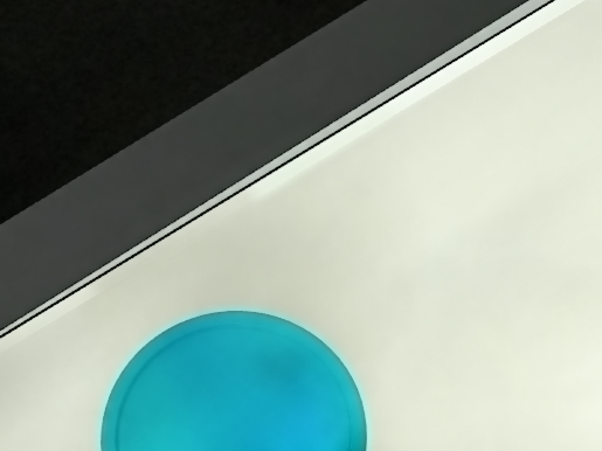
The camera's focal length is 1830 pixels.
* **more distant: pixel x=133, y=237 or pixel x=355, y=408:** pixel x=133, y=237
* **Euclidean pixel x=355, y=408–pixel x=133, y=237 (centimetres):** 29
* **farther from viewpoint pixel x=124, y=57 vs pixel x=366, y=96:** pixel x=124, y=57
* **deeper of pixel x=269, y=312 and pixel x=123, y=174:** pixel x=123, y=174
